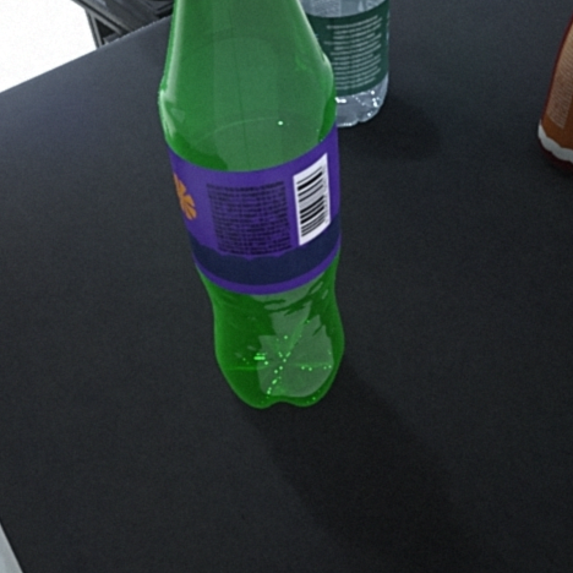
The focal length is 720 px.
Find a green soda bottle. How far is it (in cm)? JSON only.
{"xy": [247, 162], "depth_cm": 23.1}
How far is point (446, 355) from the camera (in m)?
0.365
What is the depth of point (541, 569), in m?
0.294
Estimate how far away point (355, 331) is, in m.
0.382
